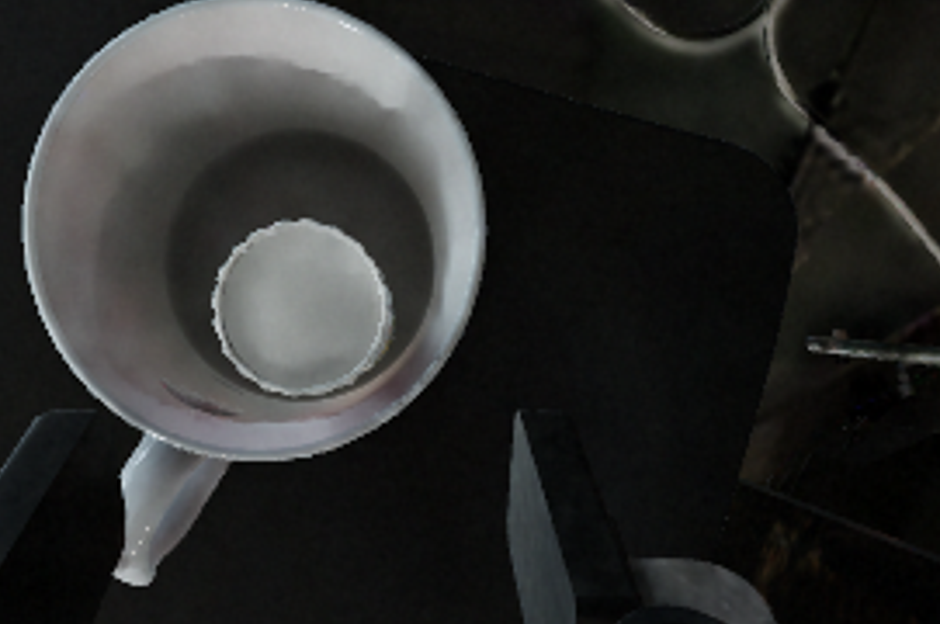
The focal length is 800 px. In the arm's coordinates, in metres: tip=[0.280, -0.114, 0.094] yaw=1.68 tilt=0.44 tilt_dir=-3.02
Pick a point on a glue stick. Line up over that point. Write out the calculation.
Glue stick: pixel (272, 320)
Where the gripper would land: (346, 420)
Offset right in the image ≈ -0.011 m
Offset up in the image ≈ 0.020 m
Image right, in the arm's axes = (cos(yaw), sin(yaw)) = (cos(1.68), sin(1.68)) = (-0.109, 0.994)
Image up, in the arm's axes = (-sin(yaw), cos(yaw)) = (-0.994, -0.109)
Move = offset right * image right + offset up * image up = -0.011 * (-0.109, 0.994) + 0.020 * (-0.994, -0.109) = (-0.019, -0.013) m
Target = tip + move = (0.280, -0.114) + (-0.019, -0.013) = (0.261, -0.127) m
Distance to move = sqrt((-0.019)^2 + (-0.013)^2) = 0.023 m
Already lined up (within 0.02 m)? 0.023 >= 0.02, so no
